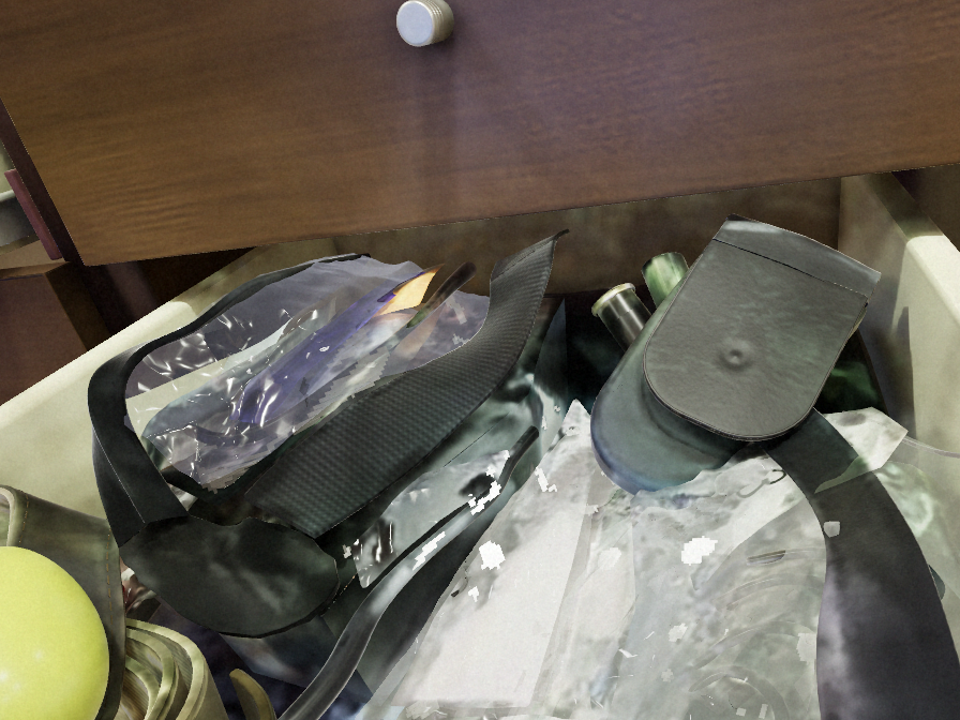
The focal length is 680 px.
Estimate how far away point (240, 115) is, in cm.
23.7
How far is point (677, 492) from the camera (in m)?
0.189
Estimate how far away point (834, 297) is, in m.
0.206
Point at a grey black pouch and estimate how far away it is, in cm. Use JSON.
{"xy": [774, 309], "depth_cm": 20.5}
